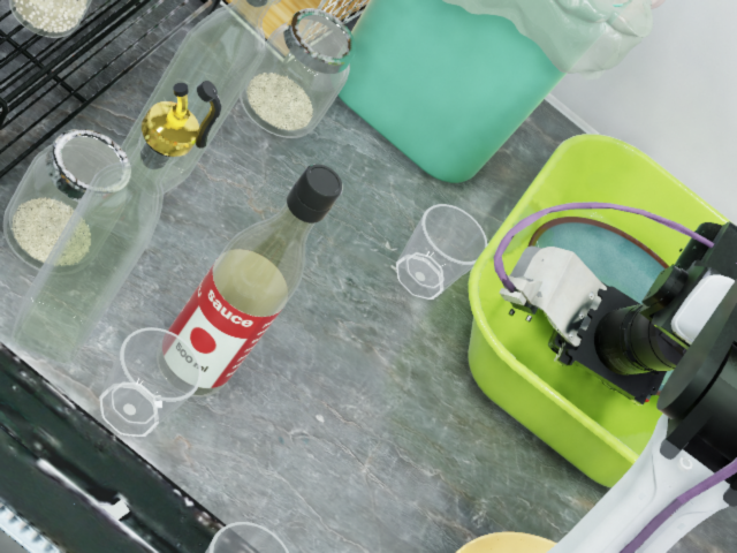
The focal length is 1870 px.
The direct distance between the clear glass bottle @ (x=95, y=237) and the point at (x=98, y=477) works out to 0.6 ft.
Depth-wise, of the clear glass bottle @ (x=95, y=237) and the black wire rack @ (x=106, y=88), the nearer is the clear glass bottle.
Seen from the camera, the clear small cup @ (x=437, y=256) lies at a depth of 5.4 ft.
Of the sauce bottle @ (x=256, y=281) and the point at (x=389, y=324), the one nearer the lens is the sauce bottle @ (x=256, y=281).
